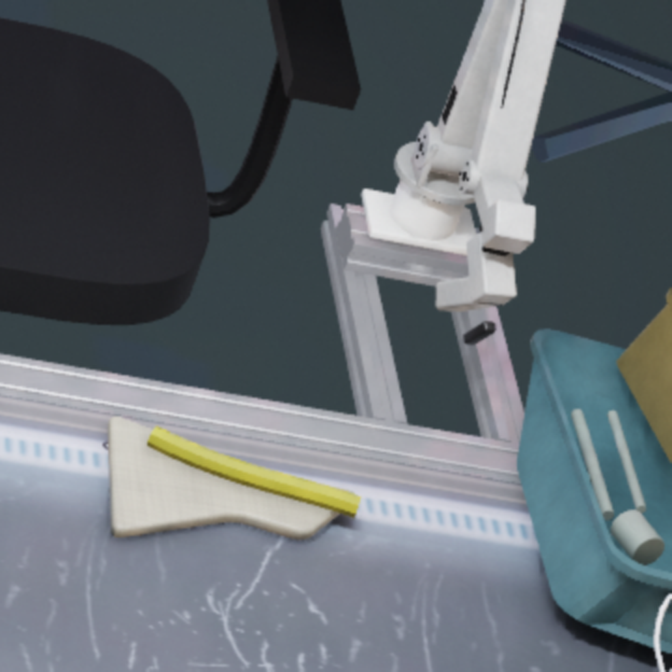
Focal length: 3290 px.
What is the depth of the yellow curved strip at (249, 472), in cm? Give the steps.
True size ~ 17.0 cm
Opposite edges: (149, 438), (356, 509)
Apparent size = sqrt((356 - 149)**2 + (509 - 438)**2) = 219 px
Distance from the camera = focal length * true size / apparent size = 3290 * 17.0 / 219 = 255.4 cm
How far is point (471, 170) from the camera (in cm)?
267.6
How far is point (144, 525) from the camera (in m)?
2.484
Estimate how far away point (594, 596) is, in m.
2.505
